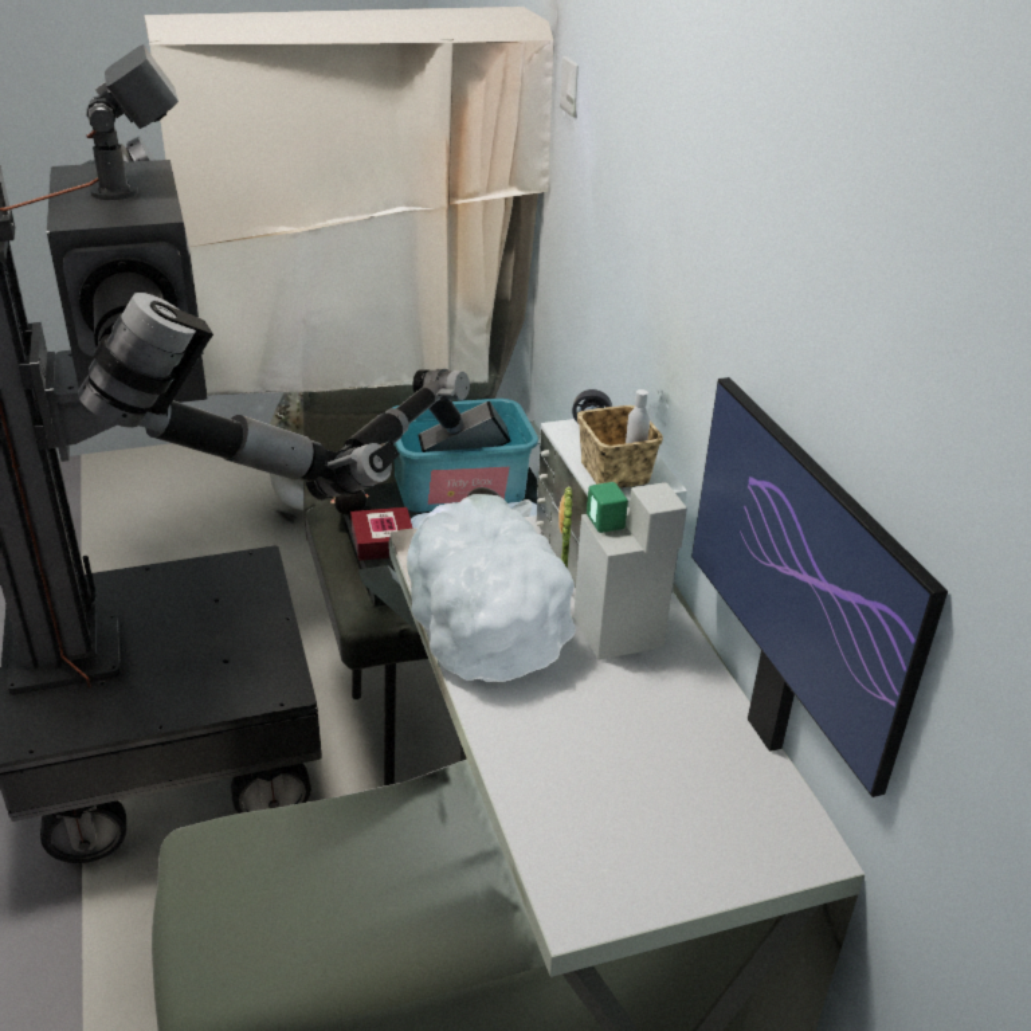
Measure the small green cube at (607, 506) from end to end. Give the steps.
Real span: about 6.5 cm
Endpoints: (607, 483), (607, 531)
Span in the image = 531 - 483 = 48 px
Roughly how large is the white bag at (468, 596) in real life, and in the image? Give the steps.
Real span: about 21.8 cm
Endpoints: (418, 621), (555, 555)
Span in the image = sqrt((555 - 418)^2 + (621 - 555)^2) = 152 px
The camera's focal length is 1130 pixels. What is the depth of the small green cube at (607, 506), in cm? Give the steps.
Distance from the camera = focal length * real span / span in the image = 1130 * 6.5 / 48 = 153.0 cm
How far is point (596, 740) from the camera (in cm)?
142.8
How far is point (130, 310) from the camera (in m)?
1.365
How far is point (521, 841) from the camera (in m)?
1.291
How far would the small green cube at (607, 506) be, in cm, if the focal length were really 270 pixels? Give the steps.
Distance from the camera = focal length * real span / span in the image = 270 * 6.5 / 48 = 36.6 cm
